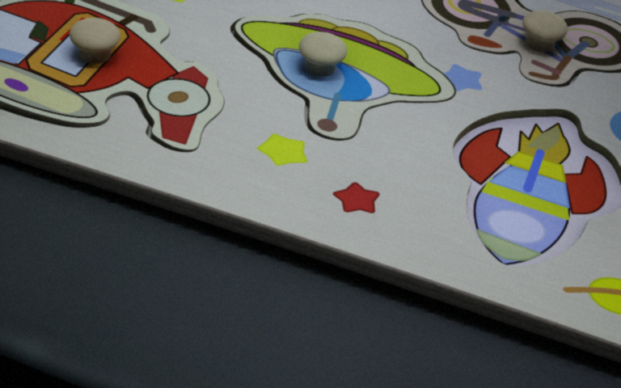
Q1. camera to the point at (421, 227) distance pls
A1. 30.2 cm

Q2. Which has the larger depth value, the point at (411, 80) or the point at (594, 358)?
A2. The point at (411, 80)

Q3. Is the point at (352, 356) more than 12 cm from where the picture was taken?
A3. Yes

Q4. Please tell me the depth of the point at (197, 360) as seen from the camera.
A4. 27.4 cm

